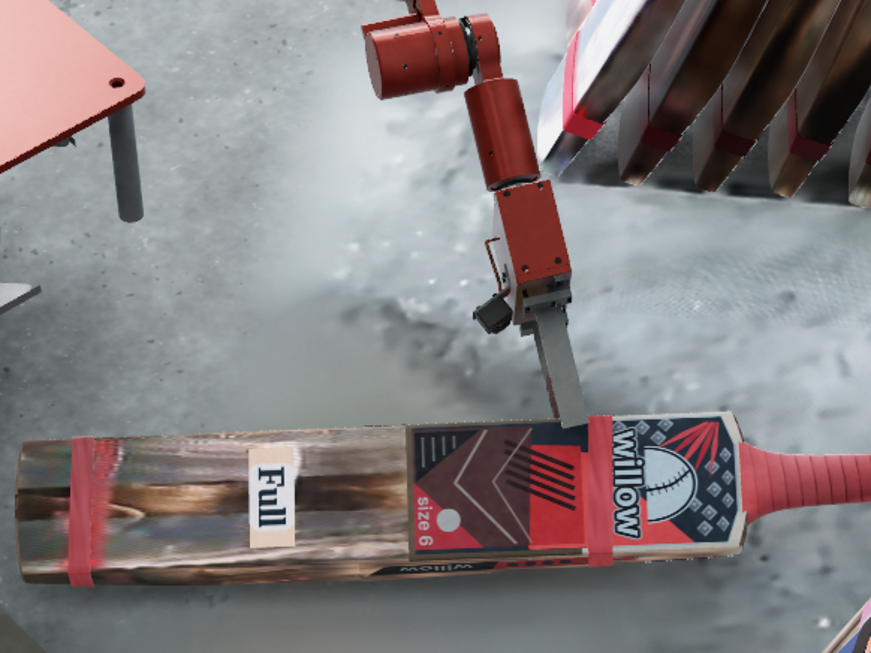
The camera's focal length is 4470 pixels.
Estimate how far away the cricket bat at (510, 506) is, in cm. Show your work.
True size ≈ 11.7 cm
Opposite edges: (507, 420), (513, 570)
Size in pixels = √((513 - 507)² + (570 - 420)²) = 150 px
Distance = focal length × true size / size in pixels = 4470 × 11.7 / 150 = 348.7 cm
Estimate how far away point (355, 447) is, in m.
3.429
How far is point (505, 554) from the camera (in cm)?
339.1
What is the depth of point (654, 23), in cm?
361.5
